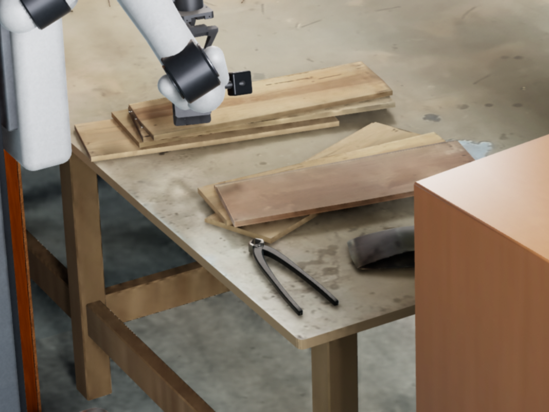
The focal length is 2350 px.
### Depth order question: does pixel 203,349 come after pixel 17,400 going away from the camera? Answer in JSON.
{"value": true}

### Could you estimate how far pixel 167,164 is from the camera (m)? Round it. Answer in JSON.
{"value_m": 4.3}

### Depth order question: does pixel 126,229 come after pixel 287,336 going away from the camera? Answer in JSON.
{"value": true}

